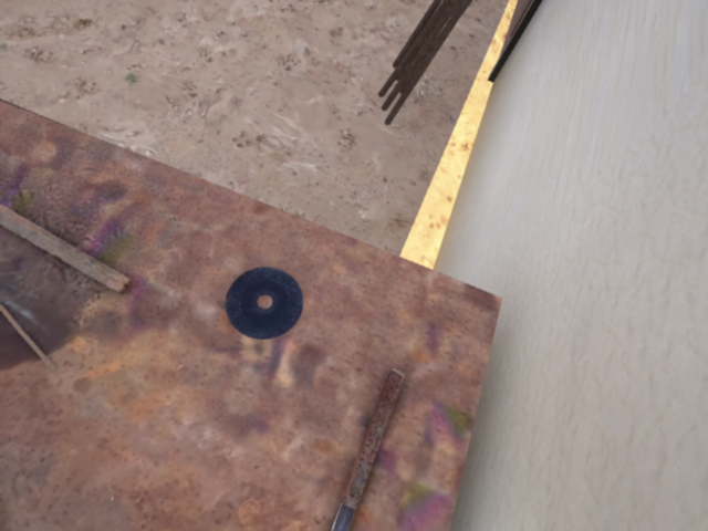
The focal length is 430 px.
The nearer to the camera, of point 343,184 and the long metal bar near 351,500, is the long metal bar near 351,500.
In the real scene, the long metal bar near 351,500 and the black disc near 261,277 are separated by 0.325 metres, point to point.
The distance between the lens and the black disc near 261,277 is 0.652 metres.
From the look of it, the flat brown strip near 29,230 is 0.619 metres from the camera.
The image puts the thin bent rod near 2,310 at a depth of 0.579 metres.
As the crow flies, point 160,476 to the flat brown strip near 29,230 is 0.392 metres.
